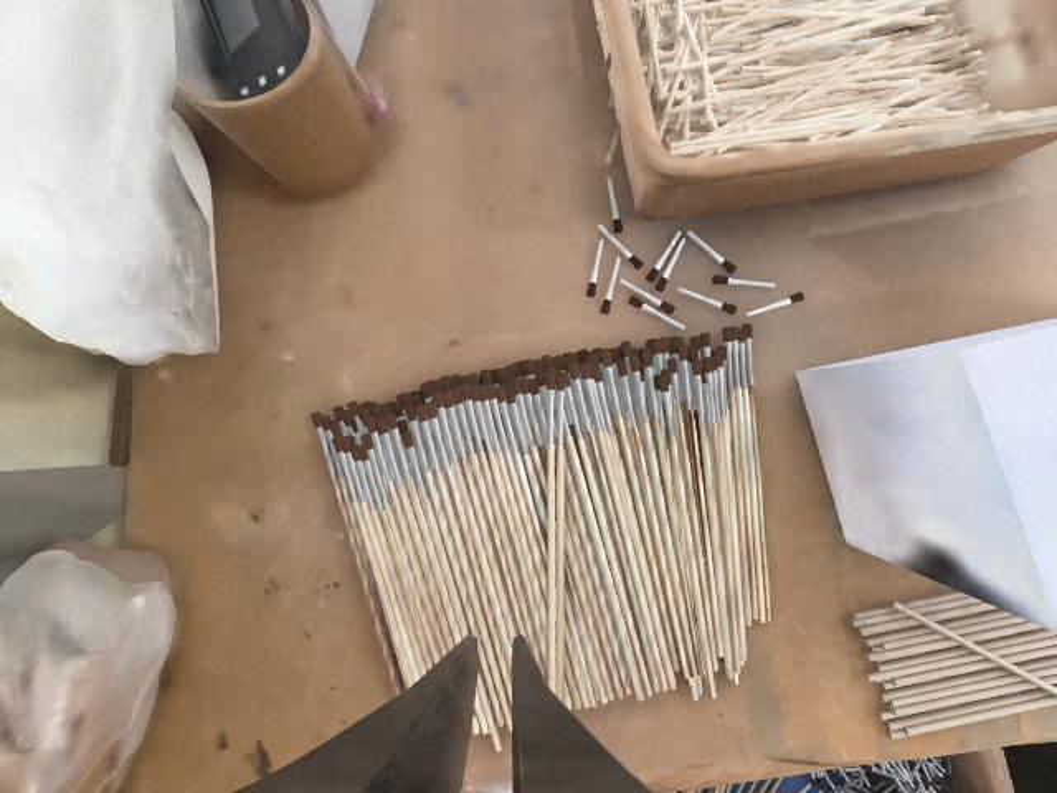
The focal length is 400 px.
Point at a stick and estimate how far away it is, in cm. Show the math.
Location: (869, 674)
Endpoints: (865, 678), (979, 655)
Apparent size = √((979 − 865)² + (678 − 655)²) = 116 px
Real size ≈ 6.8 cm
Depth = focal length × real size / apparent size = 400 × 6.8 / 116 = 23.4 cm
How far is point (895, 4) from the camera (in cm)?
26.7
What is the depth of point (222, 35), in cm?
23.5
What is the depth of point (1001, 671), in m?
0.24
